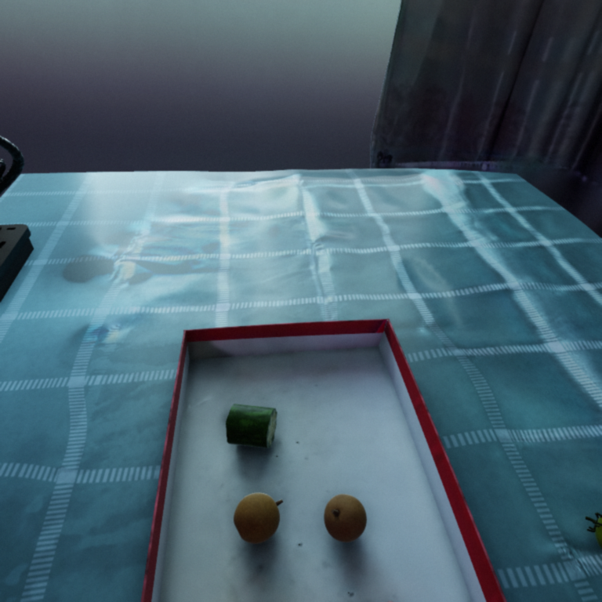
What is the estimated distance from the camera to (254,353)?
1.296 ft

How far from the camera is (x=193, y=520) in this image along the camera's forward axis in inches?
11.17

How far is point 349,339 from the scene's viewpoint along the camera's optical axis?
1.307 feet

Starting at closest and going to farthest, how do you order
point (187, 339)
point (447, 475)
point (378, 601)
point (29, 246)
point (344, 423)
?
point (378, 601), point (447, 475), point (344, 423), point (187, 339), point (29, 246)

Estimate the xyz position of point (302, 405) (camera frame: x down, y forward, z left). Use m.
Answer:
(0.086, 0.355, -0.001)

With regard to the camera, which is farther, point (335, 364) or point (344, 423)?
point (335, 364)

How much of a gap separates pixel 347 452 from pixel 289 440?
0.146 ft

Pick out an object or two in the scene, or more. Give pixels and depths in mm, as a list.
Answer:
- yellowish brown fruit (252, 524): 256 mm
- small brown longan (340, 511): 264 mm

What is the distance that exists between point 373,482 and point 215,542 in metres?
0.113

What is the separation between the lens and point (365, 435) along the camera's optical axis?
33.5 centimetres

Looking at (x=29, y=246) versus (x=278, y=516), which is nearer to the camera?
(x=278, y=516)

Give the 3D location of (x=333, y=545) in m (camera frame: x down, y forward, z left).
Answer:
(0.155, 0.274, -0.021)

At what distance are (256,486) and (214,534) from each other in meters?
0.041

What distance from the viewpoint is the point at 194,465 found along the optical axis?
0.313 meters

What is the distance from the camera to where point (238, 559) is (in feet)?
0.876

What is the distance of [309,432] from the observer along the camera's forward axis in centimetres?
33.6

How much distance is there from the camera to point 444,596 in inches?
10.02

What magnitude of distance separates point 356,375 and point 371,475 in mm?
92
